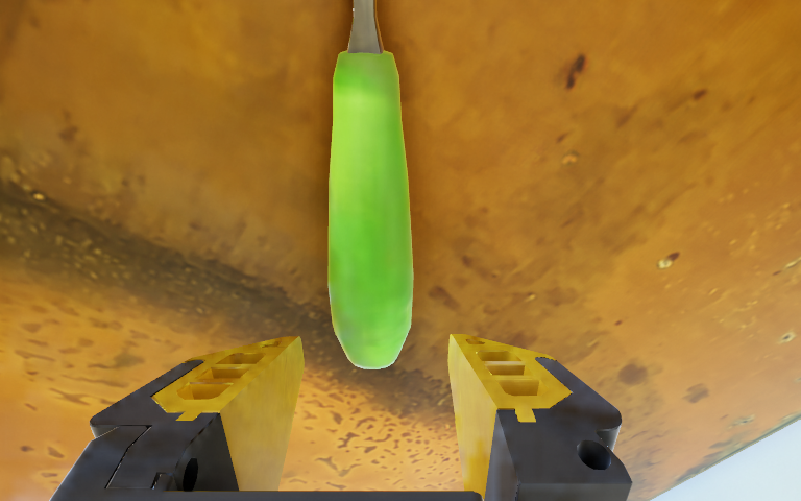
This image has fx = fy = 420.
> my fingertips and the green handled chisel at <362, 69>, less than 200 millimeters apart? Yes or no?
yes
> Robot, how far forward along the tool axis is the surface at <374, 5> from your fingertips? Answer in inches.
0.6 inches
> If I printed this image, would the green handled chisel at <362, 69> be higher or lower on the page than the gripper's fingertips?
higher
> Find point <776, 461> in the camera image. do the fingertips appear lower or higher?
higher
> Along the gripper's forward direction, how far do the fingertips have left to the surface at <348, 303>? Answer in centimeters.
1.3 centimeters
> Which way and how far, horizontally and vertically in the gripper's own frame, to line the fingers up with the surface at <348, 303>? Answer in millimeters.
11 millimeters left; 13 millimeters up
